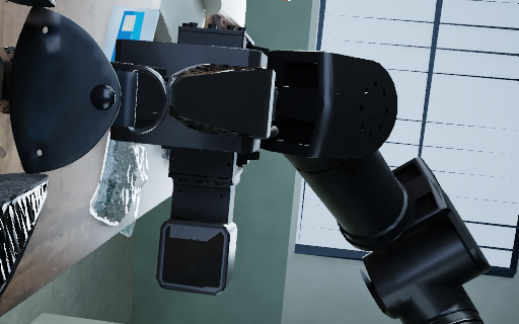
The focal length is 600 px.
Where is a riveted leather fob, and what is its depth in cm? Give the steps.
Pixel: (57, 104)
Endpoints: (56, 12), (99, 140)
Apparent size = sqrt((99 - 56)^2 + (140 - 12)^2) = 135 px
True size: about 4.2 cm
Distance = focal length * true size / apparent size = 600 * 4.2 / 135 = 18.7 cm
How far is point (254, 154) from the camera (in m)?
0.45
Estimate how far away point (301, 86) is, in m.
0.45
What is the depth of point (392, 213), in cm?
59.4
